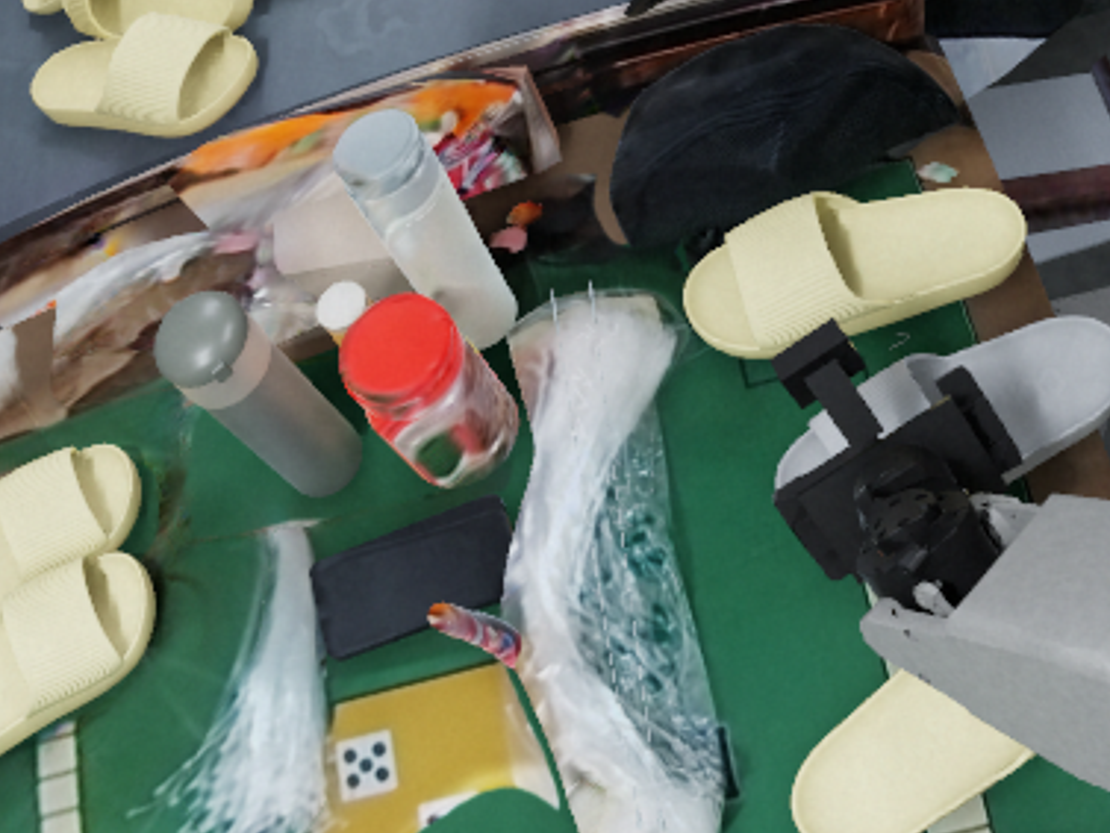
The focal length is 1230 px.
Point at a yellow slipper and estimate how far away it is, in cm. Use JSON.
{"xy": [934, 239], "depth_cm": 86.5}
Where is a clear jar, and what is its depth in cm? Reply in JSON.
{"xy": [472, 428], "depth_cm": 83.3}
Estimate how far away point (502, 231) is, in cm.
95.2
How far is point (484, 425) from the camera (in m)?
0.844
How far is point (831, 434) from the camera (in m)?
0.794
